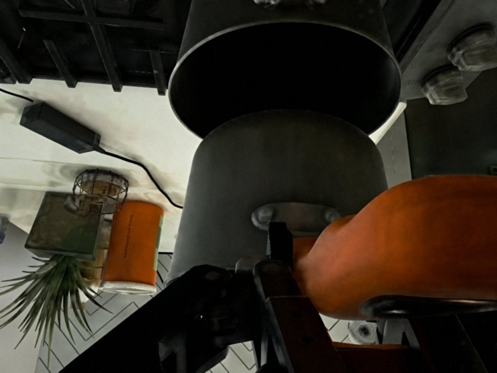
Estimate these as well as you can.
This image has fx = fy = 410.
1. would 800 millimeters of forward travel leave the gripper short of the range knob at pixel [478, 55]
No
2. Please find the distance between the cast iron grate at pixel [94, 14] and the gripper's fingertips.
380 millimeters
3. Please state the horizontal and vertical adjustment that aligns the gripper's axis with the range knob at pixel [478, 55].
Right by 241 millimeters and up by 76 millimeters
